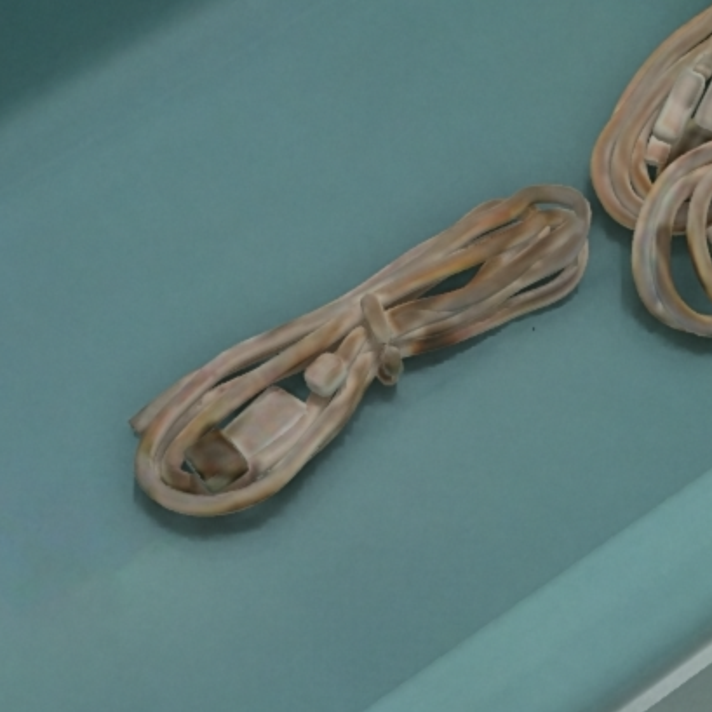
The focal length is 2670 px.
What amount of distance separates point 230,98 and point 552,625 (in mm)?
251

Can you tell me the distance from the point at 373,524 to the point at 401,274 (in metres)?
0.042

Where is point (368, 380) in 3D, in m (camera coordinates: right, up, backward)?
(0.002, -0.004, -0.446)

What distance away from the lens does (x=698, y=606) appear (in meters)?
0.251

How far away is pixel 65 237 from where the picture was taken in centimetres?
47.0

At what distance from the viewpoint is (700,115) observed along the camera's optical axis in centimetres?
47.2

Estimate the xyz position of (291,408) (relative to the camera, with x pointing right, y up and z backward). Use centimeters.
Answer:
(-1.1, -0.9, -44.1)

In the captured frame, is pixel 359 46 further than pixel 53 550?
Yes

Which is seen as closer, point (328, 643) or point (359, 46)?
point (328, 643)

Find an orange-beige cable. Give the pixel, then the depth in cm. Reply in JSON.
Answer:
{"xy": [674, 87], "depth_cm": 47.2}

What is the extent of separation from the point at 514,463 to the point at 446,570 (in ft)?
0.076

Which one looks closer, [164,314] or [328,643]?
[328,643]

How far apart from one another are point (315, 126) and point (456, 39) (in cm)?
3.3

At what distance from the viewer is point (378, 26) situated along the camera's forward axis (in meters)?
0.495

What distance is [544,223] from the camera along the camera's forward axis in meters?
0.458

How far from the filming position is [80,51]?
1.562 feet

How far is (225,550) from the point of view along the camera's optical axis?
43.8 cm

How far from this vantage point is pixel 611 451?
17.63 inches
